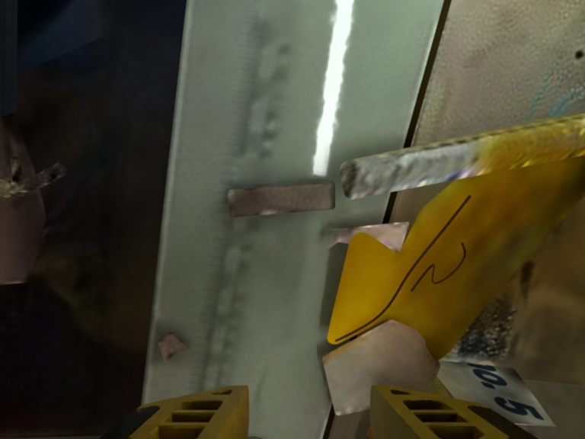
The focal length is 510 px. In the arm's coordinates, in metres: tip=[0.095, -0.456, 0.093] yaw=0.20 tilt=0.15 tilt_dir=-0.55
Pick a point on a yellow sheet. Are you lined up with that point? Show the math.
Yellow sheet: pixel (475, 235)
Spot straight below the gripper: (279, 253)
Error right in the image ~ 0.091 m
Error up in the image ~ 0.018 m
Image right, in the arm's axes = (cos(yaw), sin(yaw)) = (cos(0.20), sin(0.20)) = (0.980, 0.199)
Image up, in the arm's axes = (-sin(yaw), cos(yaw)) = (-0.199, 0.980)
Move = error right * image right + error up * image up = 0.091 * (0.980, 0.199) + 0.018 * (-0.199, 0.980) = (0.086, 0.036) m
Goal = tip + move = (0.095, -0.456) + (0.086, 0.036) = (0.181, -0.420) m
Distance to move = sqrt(0.086**2 + 0.036**2) = 0.093 m
Lined up (within 0.02 m)? 0.093 >= 0.02, so no
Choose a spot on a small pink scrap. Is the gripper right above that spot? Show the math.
Small pink scrap: pixel (171, 347)
Spot straight below the gripper: (279, 253)
Error right in the image ~ -0.059 m
Error up in the image ~ -0.049 m
Image right, in the arm's axes = (cos(yaw), sin(yaw)) = (cos(0.20), sin(0.20)) = (0.980, 0.199)
Image up, in the arm's axes = (-sin(yaw), cos(yaw)) = (-0.199, 0.980)
Move = error right * image right + error up * image up = -0.059 * (0.980, 0.199) + (-0.049) * (-0.199, 0.980) = (-0.048, -0.060) m
Goal = tip + move = (0.095, -0.456) + (-0.048, -0.060) = (0.047, -0.516) m
Distance to move = sqrt((-0.048)**2 + (-0.060)**2) = 0.077 m
Lined up (within 0.02 m)? 0.077 >= 0.02, so no
